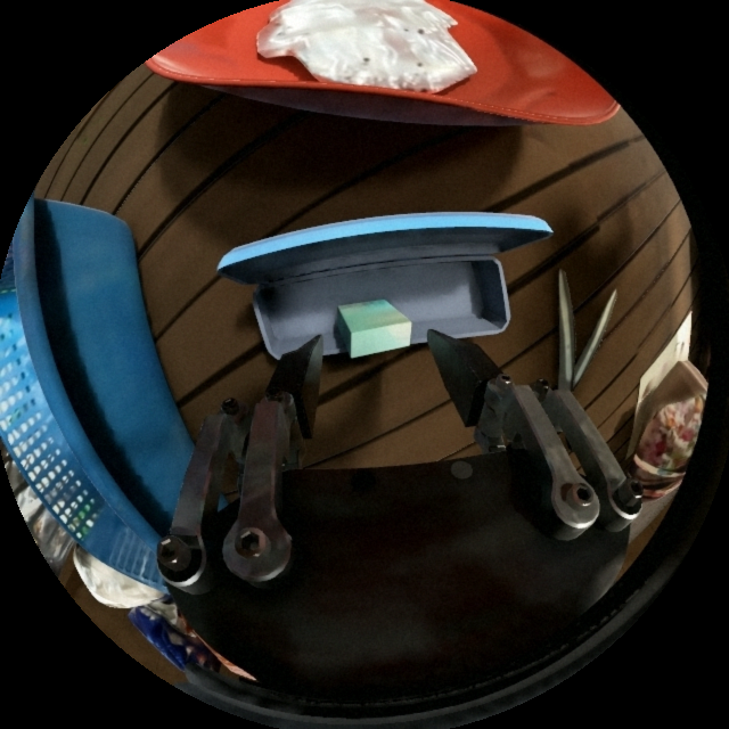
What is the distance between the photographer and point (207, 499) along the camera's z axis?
3.5cm

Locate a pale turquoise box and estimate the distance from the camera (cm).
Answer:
[379,324], 13.1 cm

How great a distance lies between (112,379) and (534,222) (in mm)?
248

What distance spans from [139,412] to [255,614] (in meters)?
0.181

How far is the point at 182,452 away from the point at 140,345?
9.7 cm

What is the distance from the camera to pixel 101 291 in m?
0.099

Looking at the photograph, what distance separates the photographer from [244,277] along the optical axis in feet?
0.387

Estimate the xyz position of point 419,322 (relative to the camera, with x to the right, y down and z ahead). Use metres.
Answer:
(0.037, -0.028, 0.169)

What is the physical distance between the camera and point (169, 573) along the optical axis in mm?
23

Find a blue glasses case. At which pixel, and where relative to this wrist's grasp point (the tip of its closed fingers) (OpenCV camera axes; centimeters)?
(304,286), offset (-4.5, -3.6, 2.6)

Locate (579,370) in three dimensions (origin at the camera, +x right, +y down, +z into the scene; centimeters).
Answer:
(21.5, 0.6, 19.5)

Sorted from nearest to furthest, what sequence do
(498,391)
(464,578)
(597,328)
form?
(464,578) → (498,391) → (597,328)

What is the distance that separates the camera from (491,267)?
141 mm

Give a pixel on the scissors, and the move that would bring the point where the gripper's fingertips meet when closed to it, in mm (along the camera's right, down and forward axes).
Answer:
[571,370], offset (192, 21, 58)

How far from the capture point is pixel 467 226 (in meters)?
0.083

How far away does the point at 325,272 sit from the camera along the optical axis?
13.2 cm

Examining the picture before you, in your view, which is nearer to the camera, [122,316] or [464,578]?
[464,578]

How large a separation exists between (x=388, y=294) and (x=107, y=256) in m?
0.201

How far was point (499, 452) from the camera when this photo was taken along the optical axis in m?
0.049

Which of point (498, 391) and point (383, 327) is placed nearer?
point (498, 391)

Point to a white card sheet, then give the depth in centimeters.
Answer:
[654, 370], 20.9 centimeters
